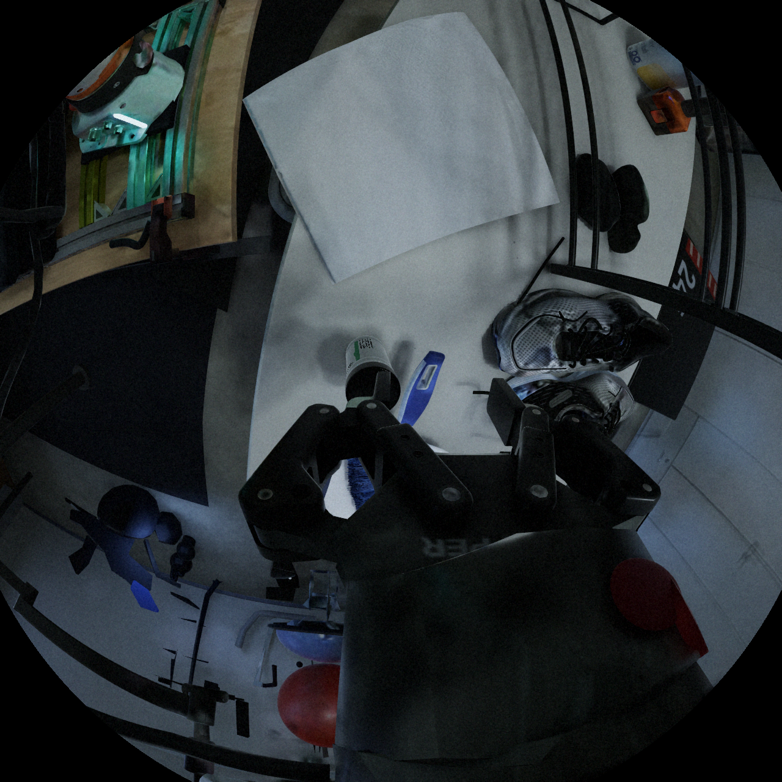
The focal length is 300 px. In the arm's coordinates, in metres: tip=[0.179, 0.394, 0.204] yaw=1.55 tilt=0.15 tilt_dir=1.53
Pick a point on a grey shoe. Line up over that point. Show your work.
Grey shoe: at (526, 350)
Spot straight below the gripper: (391, 315)
Gap right in the image: about 0.156 m
Gap up in the image: about -0.022 m
Image right, in the arm's axes = (cos(yaw), sin(yaw)) = (cos(1.55), sin(1.55)) = (0.021, 1.000)
Image up, in the arm's axes = (-sin(yaw), cos(yaw)) = (-1.000, 0.021)
Move = gap right * image right + gap up * image up = 0.156 * (0.021, 1.000) + (-0.022) * (-1.000, 0.021) = (0.025, 0.156) m
Goal = tip + move = (0.179, 0.394) + (0.025, 0.156) = (0.204, 0.550) m
Distance to move = sqrt(0.025^2 + 0.156^2) = 0.158 m
Lined up to begin with (within 0.02 m)? 0.158 >= 0.02, so no
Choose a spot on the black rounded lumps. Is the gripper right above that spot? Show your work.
Black rounded lumps: at (621, 234)
Spot straight below the gripper: (391, 315)
Gap right in the image: about 0.319 m
Gap up in the image: about 0.155 m
Image right, in the arm's axes = (cos(yaw), sin(yaw)) = (cos(1.55), sin(1.55)) = (0.021, 1.000)
Image up, in the arm's axes = (-sin(yaw), cos(yaw)) = (-1.000, 0.021)
Move = gap right * image right + gap up * image up = 0.319 * (0.021, 1.000) + 0.155 * (-1.000, 0.021) = (-0.148, 0.322) m
Goal = tip + move = (0.179, 0.394) + (-0.148, 0.322) = (0.031, 0.716) m
Distance to move = sqrt((-0.148)^2 + 0.322^2) = 0.354 m
Lined up (within 0.02 m)? 0.354 >= 0.02, so no
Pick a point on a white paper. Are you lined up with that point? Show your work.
White paper: at (378, 135)
Spot straight below the gripper: (391, 315)
Gap right in the image: about -0.023 m
Gap up in the image: about 0.211 m
Image right, in the arm's axes = (cos(yaw), sin(yaw)) = (cos(1.55), sin(1.55)) = (0.021, 1.000)
Image up, in the arm's axes = (-sin(yaw), cos(yaw)) = (-1.000, 0.021)
Move = gap right * image right + gap up * image up = -0.023 * (0.021, 1.000) + 0.211 * (-1.000, 0.021) = (-0.211, -0.019) m
Goal = tip + move = (0.179, 0.394) + (-0.211, -0.019) = (-0.032, 0.375) m
Distance to move = sqrt((-0.211)^2 + (-0.019)^2) = 0.212 m
Lined up (within 0.02 m)? 0.212 >= 0.02, so no
